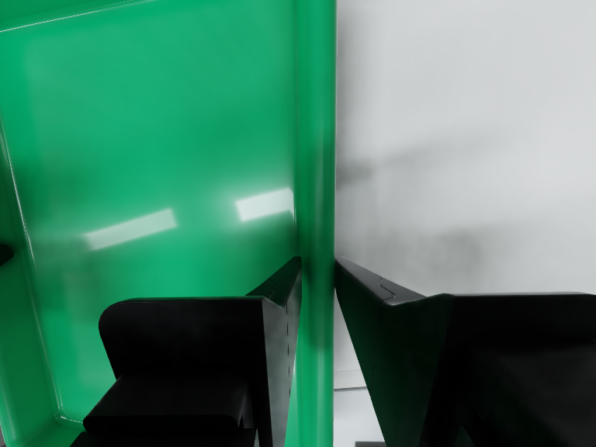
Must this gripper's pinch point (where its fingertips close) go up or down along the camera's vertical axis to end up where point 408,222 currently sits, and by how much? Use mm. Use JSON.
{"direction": "up", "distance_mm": 24}

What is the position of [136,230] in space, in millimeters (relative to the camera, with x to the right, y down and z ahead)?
(-111, 5, 135)

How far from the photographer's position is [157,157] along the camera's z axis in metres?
0.125

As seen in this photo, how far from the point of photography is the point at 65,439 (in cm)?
16.0

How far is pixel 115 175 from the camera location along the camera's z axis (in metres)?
0.132

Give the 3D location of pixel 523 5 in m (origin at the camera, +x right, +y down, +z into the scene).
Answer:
(0.136, -0.131, 0.118)

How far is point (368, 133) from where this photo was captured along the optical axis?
0.468 ft

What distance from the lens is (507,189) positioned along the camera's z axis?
132 mm

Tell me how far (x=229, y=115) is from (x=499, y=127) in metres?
0.172

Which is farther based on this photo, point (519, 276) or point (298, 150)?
point (519, 276)

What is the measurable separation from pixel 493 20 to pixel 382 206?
12.9cm

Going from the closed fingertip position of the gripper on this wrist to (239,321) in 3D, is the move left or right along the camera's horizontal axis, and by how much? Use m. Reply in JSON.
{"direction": "left", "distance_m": 0.018}

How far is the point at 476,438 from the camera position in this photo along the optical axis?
31 millimetres

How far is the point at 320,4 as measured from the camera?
0.255 feet

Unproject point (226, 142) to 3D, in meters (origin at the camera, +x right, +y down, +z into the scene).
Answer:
(-0.043, -0.048, 0.116)

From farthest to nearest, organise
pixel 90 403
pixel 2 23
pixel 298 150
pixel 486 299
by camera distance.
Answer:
pixel 90 403, pixel 2 23, pixel 298 150, pixel 486 299

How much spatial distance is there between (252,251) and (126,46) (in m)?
0.146

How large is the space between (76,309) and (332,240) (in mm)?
208

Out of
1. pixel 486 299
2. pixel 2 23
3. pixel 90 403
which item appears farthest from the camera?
pixel 90 403

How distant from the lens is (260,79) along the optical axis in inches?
4.25

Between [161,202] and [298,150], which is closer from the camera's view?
[298,150]

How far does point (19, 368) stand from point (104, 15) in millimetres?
260

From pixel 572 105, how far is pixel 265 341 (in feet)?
0.704

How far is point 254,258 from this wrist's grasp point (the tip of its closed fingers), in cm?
3.8

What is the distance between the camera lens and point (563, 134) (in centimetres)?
12.3

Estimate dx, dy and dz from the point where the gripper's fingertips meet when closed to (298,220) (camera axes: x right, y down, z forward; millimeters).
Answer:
(-8, -25, 5)
